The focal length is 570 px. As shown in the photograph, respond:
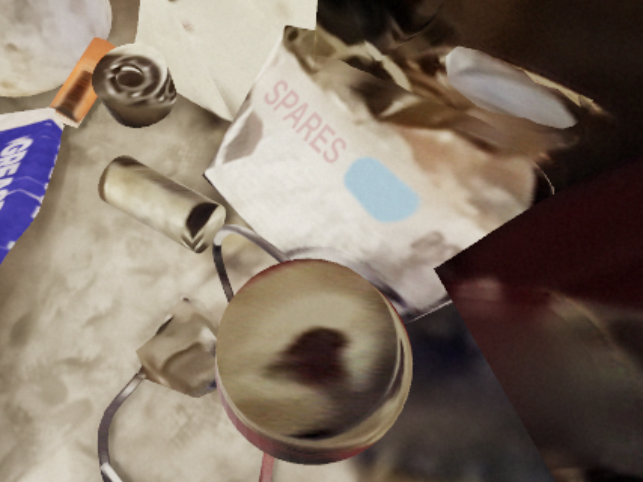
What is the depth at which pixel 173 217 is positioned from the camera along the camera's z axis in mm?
317

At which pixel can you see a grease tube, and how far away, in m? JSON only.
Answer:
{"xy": [8, 196], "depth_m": 0.332}

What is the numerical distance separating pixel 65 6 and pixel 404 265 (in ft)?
0.884

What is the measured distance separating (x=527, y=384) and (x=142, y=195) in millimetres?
226

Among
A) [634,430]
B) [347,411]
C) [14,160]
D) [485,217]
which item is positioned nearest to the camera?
[347,411]

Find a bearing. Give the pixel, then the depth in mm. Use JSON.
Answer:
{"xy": [133, 74], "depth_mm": 378}

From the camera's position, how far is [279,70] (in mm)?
307

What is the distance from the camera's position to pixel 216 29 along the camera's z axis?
312 mm

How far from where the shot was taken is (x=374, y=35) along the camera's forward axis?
271 mm

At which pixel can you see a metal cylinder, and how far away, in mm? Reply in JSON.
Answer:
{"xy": [160, 196], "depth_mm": 321}

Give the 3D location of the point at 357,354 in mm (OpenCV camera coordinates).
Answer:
(11, 36, 178)

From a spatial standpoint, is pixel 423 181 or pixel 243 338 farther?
pixel 423 181

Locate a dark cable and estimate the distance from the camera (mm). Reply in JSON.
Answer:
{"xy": [103, 437], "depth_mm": 296}

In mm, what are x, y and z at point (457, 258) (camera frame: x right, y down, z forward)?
(55, 7, 230)

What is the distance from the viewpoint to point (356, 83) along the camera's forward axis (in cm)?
28.6

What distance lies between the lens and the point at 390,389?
0.585 feet

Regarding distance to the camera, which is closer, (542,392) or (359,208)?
(542,392)

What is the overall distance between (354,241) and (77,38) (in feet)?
0.794

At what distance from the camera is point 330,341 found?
0.180 metres

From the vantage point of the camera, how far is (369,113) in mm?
281

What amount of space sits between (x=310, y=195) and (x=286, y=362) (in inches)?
5.25
